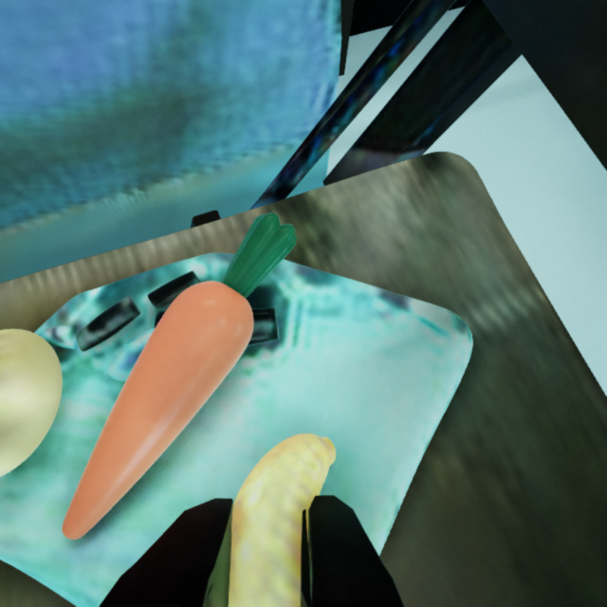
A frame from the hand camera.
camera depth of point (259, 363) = 157 mm
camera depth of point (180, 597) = 76 mm
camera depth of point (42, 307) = 178 mm
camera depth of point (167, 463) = 146 mm
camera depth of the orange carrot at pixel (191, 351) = 130 mm
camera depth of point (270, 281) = 161 mm
